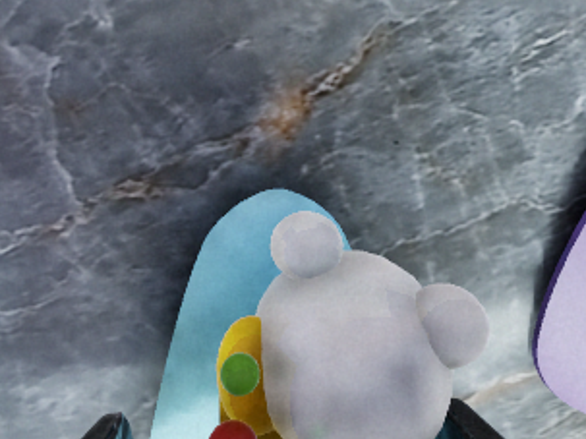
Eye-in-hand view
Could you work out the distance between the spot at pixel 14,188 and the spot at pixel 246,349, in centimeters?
I get 8 centimeters.
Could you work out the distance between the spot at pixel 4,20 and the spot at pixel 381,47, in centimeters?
I get 10 centimeters.
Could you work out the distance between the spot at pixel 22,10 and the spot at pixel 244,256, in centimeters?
I get 9 centimeters.
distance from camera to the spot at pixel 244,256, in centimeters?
Approximately 10 centimeters.
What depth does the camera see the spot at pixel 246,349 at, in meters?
The spot at pixel 246,349 sits about 0.07 meters away.
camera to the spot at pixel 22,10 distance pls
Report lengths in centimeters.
The depth is 9 centimeters.
